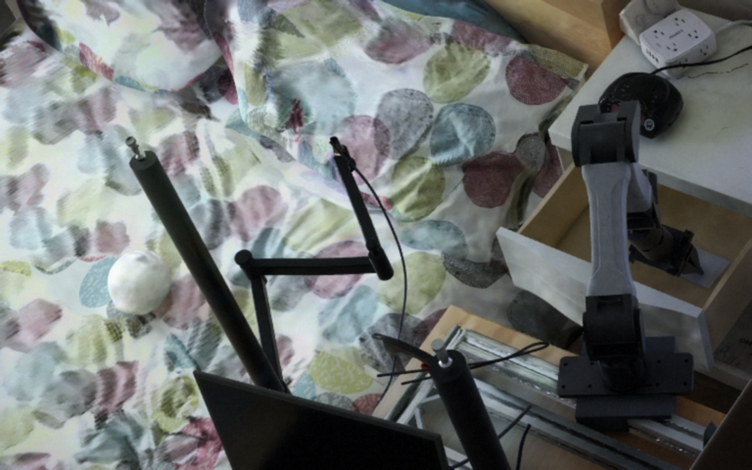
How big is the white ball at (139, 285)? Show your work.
Actual size ≈ 12.2 cm
Endpoints: (139, 250), (139, 314)
Apparent size = 314 - 250 = 64 px
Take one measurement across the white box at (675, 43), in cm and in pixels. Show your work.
Actual size ≈ 11.6 cm
Endpoints: (649, 60), (706, 24)
Apparent size = √((706 - 649)² + (60 - 24)²) = 67 px
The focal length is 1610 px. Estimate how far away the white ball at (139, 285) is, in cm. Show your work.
Distance = focal length × actual size / apparent size = 1610 × 12.2 / 64 = 306.9 cm
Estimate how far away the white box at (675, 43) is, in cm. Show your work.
Distance = focal length × actual size / apparent size = 1610 × 11.6 / 67 = 278.7 cm
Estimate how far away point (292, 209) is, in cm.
323.4
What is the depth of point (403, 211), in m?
3.070
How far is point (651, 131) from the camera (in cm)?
274.6
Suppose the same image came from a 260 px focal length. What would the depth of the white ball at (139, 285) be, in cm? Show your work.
Distance = focal length × actual size / apparent size = 260 × 12.2 / 64 = 49.6 cm
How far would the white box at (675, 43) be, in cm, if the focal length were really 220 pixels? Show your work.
Distance = focal length × actual size / apparent size = 220 × 11.6 / 67 = 38.1 cm
